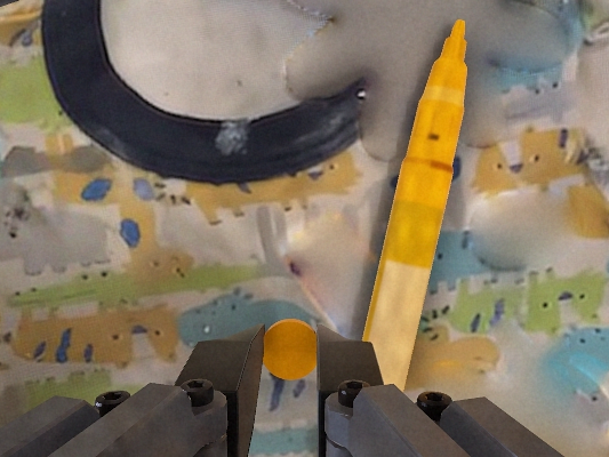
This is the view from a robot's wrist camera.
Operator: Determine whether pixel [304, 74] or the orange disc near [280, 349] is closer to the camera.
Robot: The orange disc near [280, 349]
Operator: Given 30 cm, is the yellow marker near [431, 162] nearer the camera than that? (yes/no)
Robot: Yes
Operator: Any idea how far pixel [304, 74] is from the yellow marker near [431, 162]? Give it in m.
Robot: Around 0.051 m
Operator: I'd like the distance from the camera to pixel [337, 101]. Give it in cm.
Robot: Around 19.6 cm
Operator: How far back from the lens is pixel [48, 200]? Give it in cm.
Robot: Around 19.6 cm
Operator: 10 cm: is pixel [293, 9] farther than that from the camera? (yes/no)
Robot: Yes
